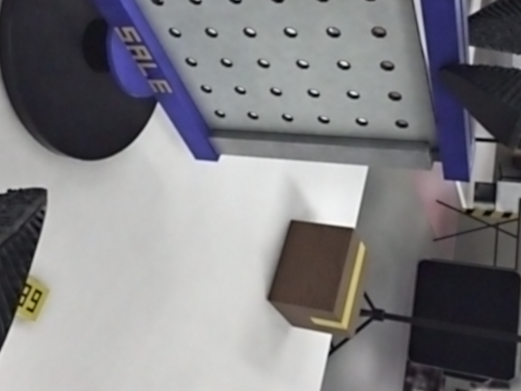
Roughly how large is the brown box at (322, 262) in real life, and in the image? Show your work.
Actual size ≈ 12.8 cm
Endpoints: (308, 329), (331, 224)
Size in pixels = sqrt((331 - 308)^2 + (329 - 224)^2) = 107 px
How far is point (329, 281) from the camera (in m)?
0.692
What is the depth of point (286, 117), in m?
0.427
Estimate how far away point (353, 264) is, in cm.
72.5
